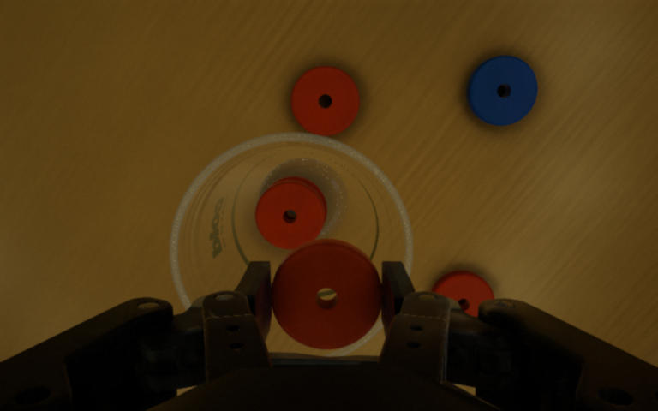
The red-orange disc at <314, 79>: less than 23 cm from camera? Format: JSON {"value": false}
I'd like to know the distance between the blue disc at <500, 68> and the red-orange disc at <314, 79>. Answer in centimetres. Format: JSON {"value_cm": 10.1}
Depth of the blue disc at <500, 68> from the viewer? Answer in centimetres. Format: JSON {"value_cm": 29.9}
From the camera, how far is the spot at pixel <266, 31>? Answer in centimetres. Format: JSON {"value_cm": 30.2}
At what distance from the camera does the spot at pixel <167, 153> appear? Answer in centimetres. Format: JSON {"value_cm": 31.5}
Please give distance of the spot at pixel <507, 205> from the spot at pixel <11, 244>. Answer in centimetres. Format: JSON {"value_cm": 29.2}
Depth to the spot at pixel <11, 244>, please. Answer in centimetres. Format: JSON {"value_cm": 32.4}
